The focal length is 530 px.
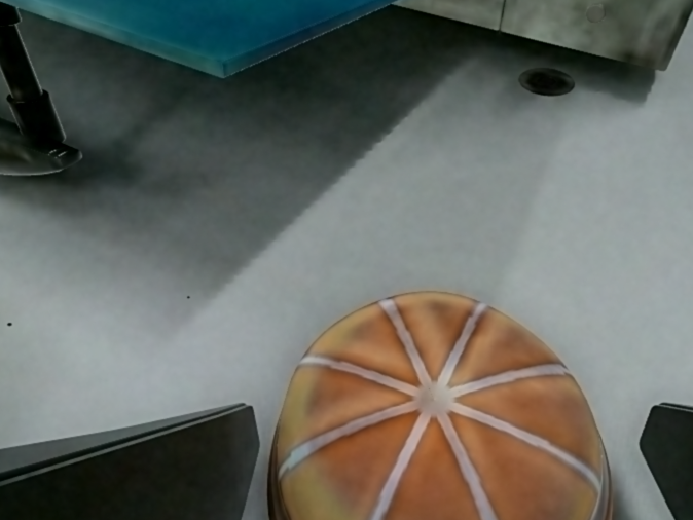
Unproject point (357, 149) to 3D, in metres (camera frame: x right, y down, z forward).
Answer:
(0.004, -0.039, 0.188)

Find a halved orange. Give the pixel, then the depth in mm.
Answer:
(502, 488), 69 mm

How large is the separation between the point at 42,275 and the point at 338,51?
0.499ft

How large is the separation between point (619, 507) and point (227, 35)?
12.3cm

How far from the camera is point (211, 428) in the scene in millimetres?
77

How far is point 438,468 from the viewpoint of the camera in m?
0.071

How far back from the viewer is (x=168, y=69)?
9.11 inches

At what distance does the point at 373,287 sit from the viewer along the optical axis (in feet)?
0.475

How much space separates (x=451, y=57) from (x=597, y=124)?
7.3 cm

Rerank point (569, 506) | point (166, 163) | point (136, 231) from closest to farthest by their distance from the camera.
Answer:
point (569, 506)
point (136, 231)
point (166, 163)

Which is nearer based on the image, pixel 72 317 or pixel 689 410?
pixel 689 410

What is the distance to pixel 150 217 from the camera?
16.8cm

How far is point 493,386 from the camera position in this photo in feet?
0.265

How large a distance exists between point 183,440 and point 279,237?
0.314 feet

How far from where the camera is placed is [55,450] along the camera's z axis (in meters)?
0.050

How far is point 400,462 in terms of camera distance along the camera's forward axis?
0.073 metres

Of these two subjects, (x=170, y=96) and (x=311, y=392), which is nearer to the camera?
(x=311, y=392)

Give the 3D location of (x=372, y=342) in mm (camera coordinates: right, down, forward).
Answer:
(5, 14, 90)
